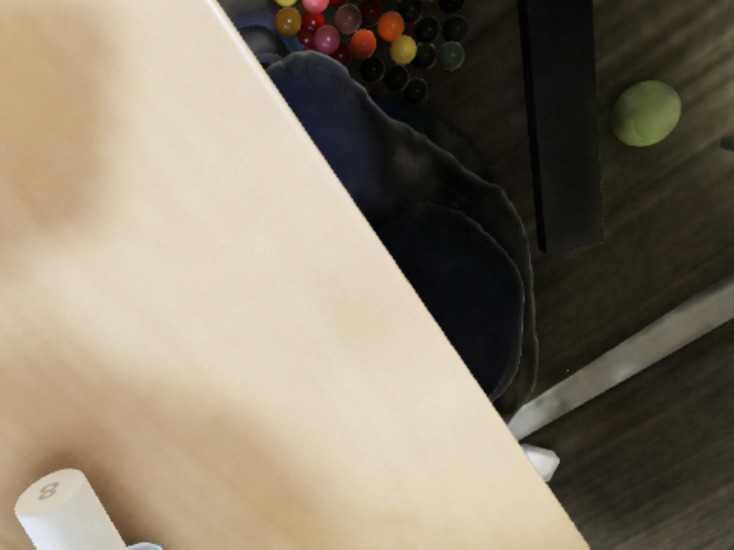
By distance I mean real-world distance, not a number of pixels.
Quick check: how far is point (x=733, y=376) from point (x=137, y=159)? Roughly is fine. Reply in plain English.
Going straight from point (x=733, y=376) to point (x=137, y=159) covers 111 cm.
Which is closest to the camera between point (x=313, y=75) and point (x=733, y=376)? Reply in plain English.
From the camera's viewpoint, the closer of point (x=313, y=75) and point (x=733, y=376) is point (x=313, y=75).
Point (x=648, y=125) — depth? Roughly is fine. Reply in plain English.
Point (x=648, y=125) lies at roughly 92 cm from the camera.
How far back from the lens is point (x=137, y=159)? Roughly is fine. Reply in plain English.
The range from the camera to point (x=137, y=159) is 16 cm.
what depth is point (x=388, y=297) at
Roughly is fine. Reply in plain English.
Relative to the camera, point (x=388, y=297) sits at a depth of 18 cm.
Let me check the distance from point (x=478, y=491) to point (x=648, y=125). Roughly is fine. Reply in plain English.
The estimated distance from point (x=648, y=125) to point (x=478, y=491) is 79 cm.
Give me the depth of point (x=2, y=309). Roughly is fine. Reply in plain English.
The range from the camera to point (x=2, y=309) is 16 cm.
